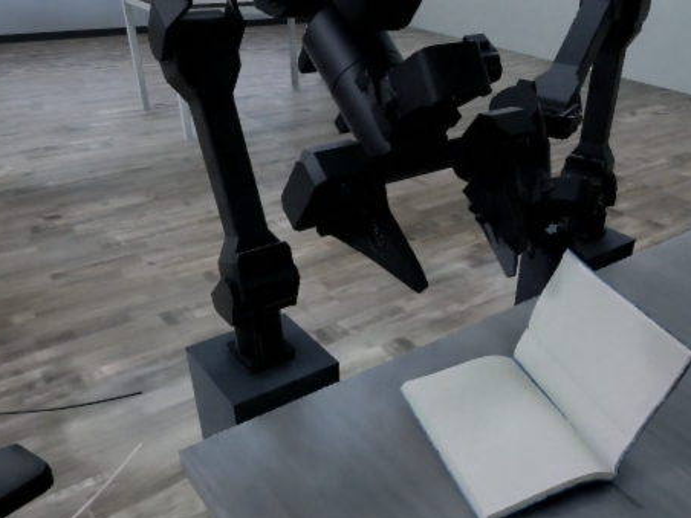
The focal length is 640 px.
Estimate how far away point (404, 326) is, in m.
2.250
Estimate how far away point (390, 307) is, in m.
2.349
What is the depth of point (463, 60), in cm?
37.6
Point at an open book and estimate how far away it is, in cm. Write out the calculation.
Pixel: (555, 428)
Edges: (463, 495), (666, 328)
Span in pixels = sqrt((666 - 463)^2 + (495 - 328)^2) = 263 px
Actual span ≈ 25.1 cm
Depth = focal length * actual span / span in pixels = 640 * 25.1 / 263 = 61.1 cm
